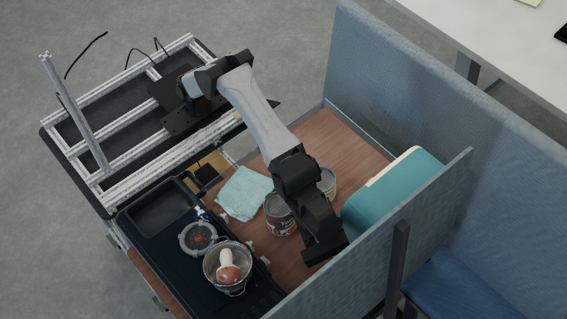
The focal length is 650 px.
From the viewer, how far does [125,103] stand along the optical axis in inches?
67.08

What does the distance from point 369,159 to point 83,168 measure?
686mm

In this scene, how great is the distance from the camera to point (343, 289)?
120.0 cm

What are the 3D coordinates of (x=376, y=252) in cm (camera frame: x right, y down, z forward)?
(17.0, 17.1, 119.2)

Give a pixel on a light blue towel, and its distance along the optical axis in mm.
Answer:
[246,197], 1455 mm

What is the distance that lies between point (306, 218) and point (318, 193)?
0.165 feet

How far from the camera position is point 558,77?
1.55 m

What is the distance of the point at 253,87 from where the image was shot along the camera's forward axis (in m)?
1.16

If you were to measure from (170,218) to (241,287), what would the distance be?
0.25 meters

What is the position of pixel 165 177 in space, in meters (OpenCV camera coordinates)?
(-0.284, 0.043, 1.558)

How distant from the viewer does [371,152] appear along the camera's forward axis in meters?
1.51

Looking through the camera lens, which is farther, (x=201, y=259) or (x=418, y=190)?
(x=201, y=259)

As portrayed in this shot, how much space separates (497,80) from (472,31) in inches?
33.86

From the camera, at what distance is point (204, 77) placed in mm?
1187

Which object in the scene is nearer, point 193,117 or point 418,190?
point 418,190

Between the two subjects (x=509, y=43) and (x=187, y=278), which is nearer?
(x=187, y=278)

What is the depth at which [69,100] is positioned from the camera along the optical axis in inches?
52.31

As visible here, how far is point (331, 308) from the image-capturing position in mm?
1221
